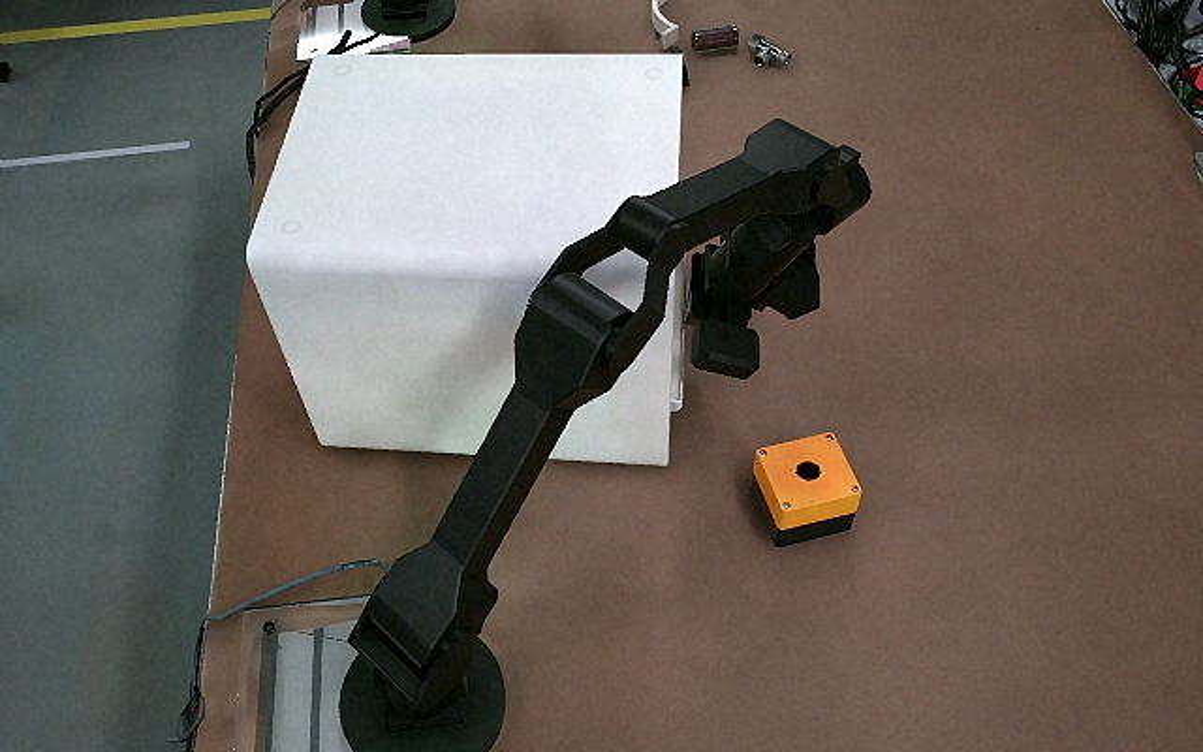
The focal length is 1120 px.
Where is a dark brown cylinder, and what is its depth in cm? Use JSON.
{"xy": [707, 40], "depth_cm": 153.4}
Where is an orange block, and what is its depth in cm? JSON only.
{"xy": [790, 491], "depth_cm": 101.1}
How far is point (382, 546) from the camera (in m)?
1.058
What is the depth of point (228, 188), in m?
2.525
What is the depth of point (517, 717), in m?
0.948
